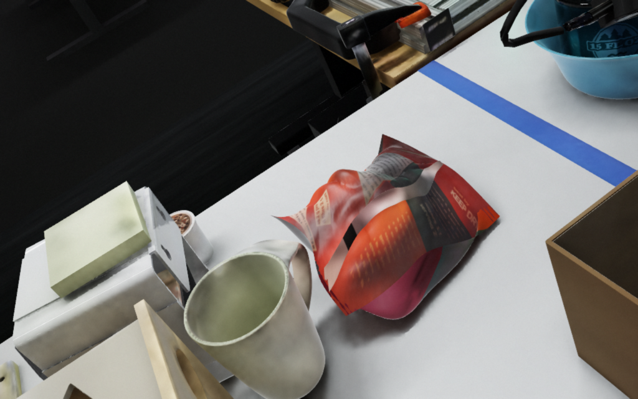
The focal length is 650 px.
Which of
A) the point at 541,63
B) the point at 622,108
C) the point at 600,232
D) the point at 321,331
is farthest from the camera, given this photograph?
the point at 541,63

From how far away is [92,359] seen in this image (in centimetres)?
42.7

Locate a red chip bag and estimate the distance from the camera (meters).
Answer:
(387, 214), 0.516 meters

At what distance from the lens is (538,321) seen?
472 millimetres

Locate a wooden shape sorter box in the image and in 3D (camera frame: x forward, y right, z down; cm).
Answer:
(164,353), at (39.5, -9.4, 9.4)

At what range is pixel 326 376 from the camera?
1.667ft

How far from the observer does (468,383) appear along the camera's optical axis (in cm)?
45.8

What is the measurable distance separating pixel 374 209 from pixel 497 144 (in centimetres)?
17.7

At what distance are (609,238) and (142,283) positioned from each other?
0.310 meters

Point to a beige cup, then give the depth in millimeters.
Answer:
(270, 319), 431 millimeters

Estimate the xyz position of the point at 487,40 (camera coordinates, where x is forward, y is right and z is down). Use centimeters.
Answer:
(75.7, 19.6, -18.5)

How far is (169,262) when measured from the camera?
1.596 ft

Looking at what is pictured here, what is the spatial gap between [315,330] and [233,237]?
0.211 metres

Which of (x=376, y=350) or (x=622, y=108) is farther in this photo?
(x=622, y=108)

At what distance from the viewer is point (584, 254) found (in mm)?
386

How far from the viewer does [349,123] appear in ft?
2.439

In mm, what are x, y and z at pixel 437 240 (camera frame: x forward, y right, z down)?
(520, 95, 33)

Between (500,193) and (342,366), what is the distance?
0.681 ft

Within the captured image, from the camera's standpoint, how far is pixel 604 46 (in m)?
0.578

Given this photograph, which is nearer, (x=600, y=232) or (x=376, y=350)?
(x=600, y=232)
